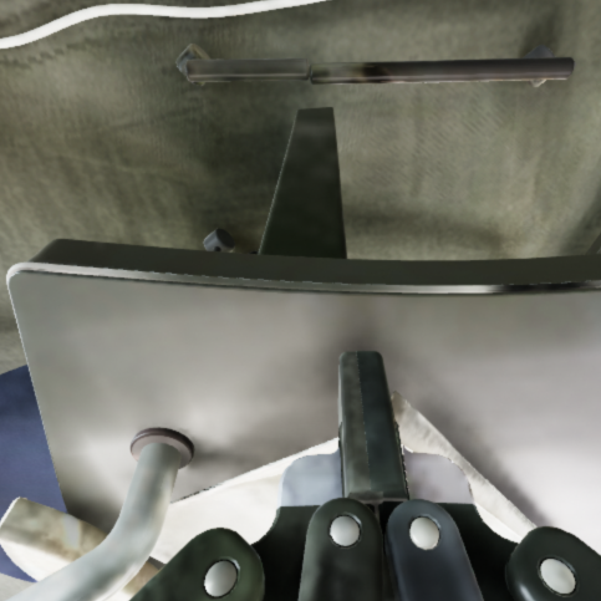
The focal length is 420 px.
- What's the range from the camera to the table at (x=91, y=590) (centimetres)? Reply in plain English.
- 10.9 cm.
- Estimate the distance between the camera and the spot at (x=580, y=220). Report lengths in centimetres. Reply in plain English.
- 81.4 cm.
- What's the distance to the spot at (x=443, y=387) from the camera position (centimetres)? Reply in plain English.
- Looks like 11.8 cm.
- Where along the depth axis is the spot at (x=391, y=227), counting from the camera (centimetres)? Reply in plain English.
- Somewhere near 83.8 cm.
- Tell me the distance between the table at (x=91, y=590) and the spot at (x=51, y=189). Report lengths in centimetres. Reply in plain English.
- Somewhere around 87.4 cm.
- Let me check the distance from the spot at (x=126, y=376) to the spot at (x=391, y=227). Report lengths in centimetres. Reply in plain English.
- I get 77.5 cm.
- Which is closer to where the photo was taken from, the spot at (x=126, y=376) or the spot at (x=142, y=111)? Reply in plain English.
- The spot at (x=126, y=376), it seems.
